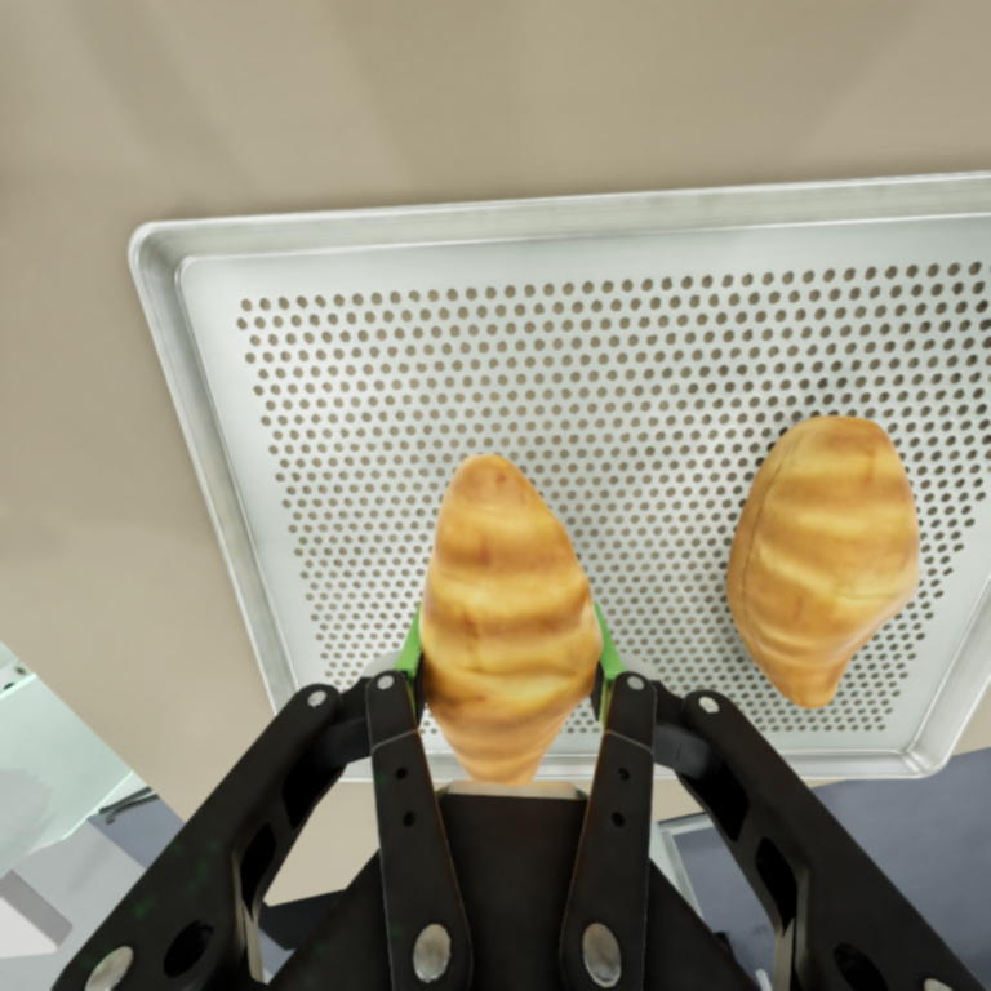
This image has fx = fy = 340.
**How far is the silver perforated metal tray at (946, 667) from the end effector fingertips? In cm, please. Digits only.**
26.7

